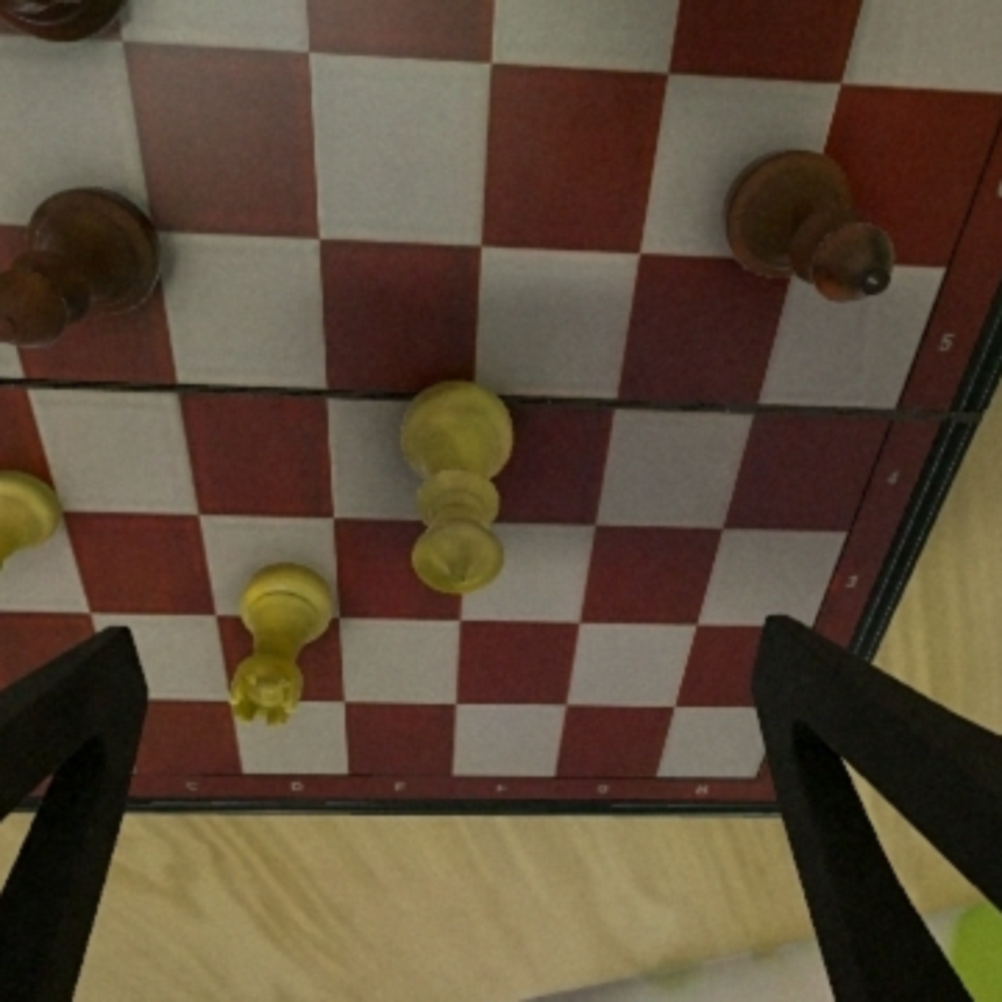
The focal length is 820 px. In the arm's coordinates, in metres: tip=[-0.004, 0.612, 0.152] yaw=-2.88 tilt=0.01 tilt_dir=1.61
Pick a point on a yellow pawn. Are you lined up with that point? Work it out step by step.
Yellow pawn: pixel (6, 505)
Where the gripper would land: (453, 396)
Offset right in the image ≈ -0.108 m
Offset up in the image ≈ -0.027 m
Image right, in the arm's axes = (cos(yaw), sin(yaw)) = (cos(-2.88), sin(-2.88)) = (-0.966, -0.259)
Image up, in the arm's axes = (-sin(yaw), cos(yaw)) = (0.259, -0.966)
Move = offset right × image right + offset up × image up = -0.108 × (-0.966, -0.259) + (-0.027) × (0.259, -0.966) = (0.097, 0.054) m
New position = tip + move = (-0.004, 0.612) + (0.097, 0.054) = (0.093, 0.666) m
Length of the move = √(0.097² + 0.054²) = 0.111 m
Lined up (within 0.02 m)? 0.111 ≥ 0.02, so no
